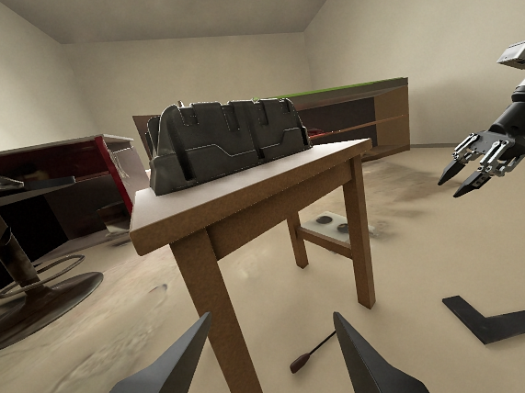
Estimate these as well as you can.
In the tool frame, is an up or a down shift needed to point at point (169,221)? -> up
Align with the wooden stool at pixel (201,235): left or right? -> left
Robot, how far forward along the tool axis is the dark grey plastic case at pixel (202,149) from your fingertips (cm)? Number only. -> 20.7
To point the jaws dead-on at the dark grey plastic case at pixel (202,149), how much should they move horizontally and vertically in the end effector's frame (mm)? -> left 119, up 111
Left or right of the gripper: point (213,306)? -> left
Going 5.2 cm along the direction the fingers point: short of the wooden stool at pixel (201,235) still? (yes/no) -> Yes
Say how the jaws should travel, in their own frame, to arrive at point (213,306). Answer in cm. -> left 7.0, down 8.5, forward 11.8
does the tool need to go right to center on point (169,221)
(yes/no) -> No
